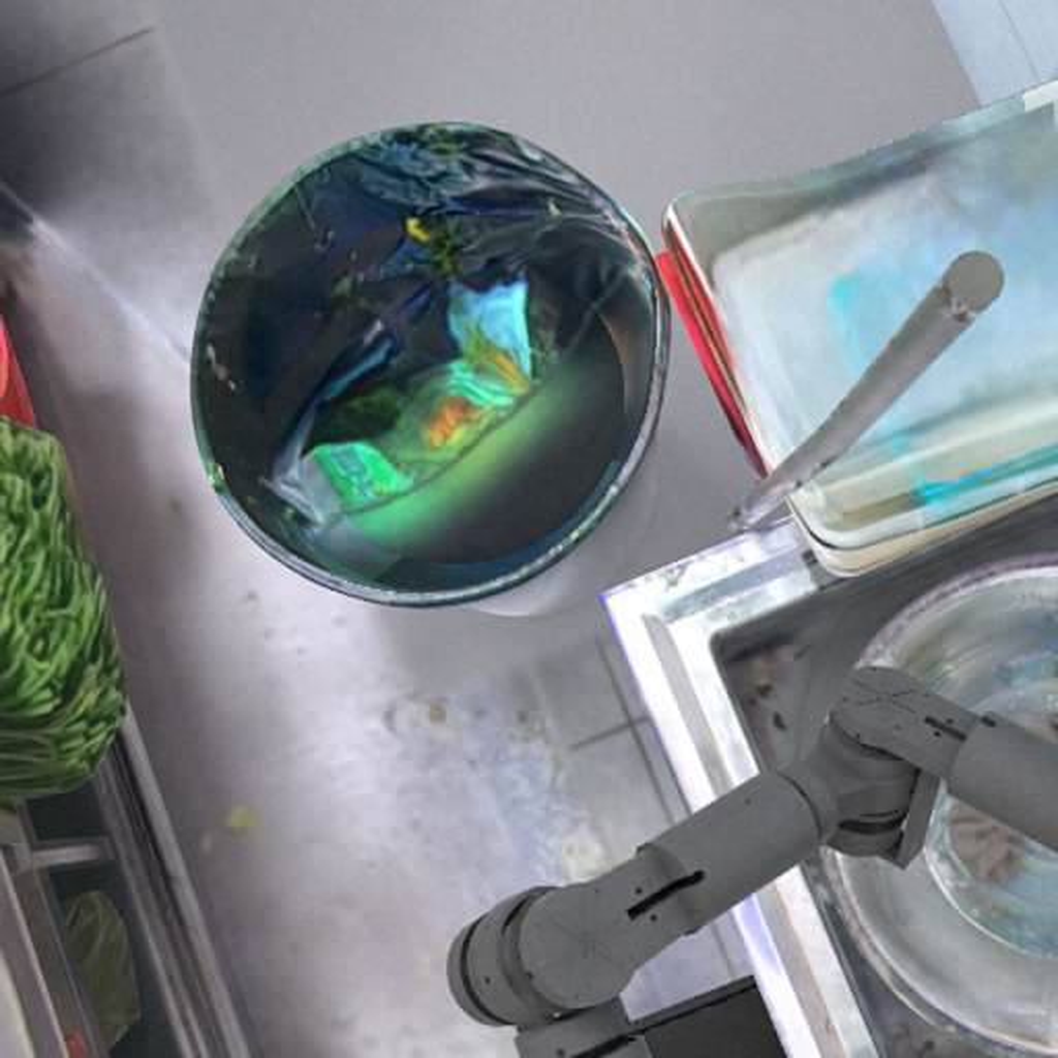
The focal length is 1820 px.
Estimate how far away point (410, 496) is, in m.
1.977
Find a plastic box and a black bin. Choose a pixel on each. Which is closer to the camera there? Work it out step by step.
Plastic box: pixel (922, 536), depth ≈ 158.4 cm
Black bin: pixel (358, 441), depth ≈ 198.0 cm
Compare the depths: 158.4 < 198.0
Closer to the camera: plastic box
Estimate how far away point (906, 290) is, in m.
1.510
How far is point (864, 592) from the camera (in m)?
1.810
